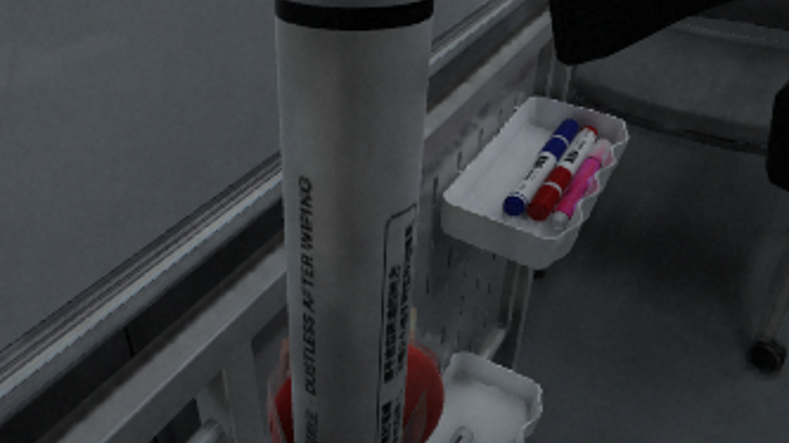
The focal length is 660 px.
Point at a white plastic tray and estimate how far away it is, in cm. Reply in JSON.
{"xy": [498, 169], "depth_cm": 53.6}
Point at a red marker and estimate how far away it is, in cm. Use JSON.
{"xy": [576, 155], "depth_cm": 52.7}
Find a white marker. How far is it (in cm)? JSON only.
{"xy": [318, 406], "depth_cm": 8.1}
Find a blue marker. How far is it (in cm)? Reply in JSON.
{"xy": [550, 148], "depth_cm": 53.2}
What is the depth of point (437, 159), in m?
0.437
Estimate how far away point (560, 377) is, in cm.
118.6
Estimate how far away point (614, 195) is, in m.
1.672
